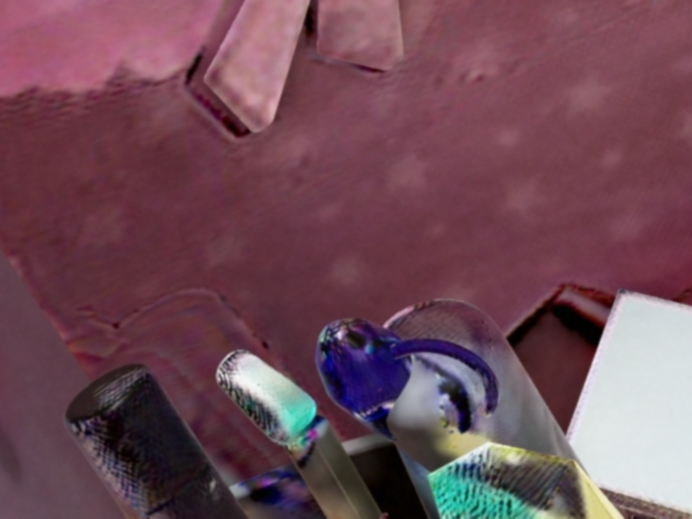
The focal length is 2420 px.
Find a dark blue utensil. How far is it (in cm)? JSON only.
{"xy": [367, 374], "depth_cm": 35.4}
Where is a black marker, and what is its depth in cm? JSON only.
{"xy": [173, 478], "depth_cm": 34.2}
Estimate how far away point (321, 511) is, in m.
0.393
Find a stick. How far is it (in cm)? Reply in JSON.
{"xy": [336, 495], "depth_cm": 37.7}
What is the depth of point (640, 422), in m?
0.424
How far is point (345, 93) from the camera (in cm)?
41.8
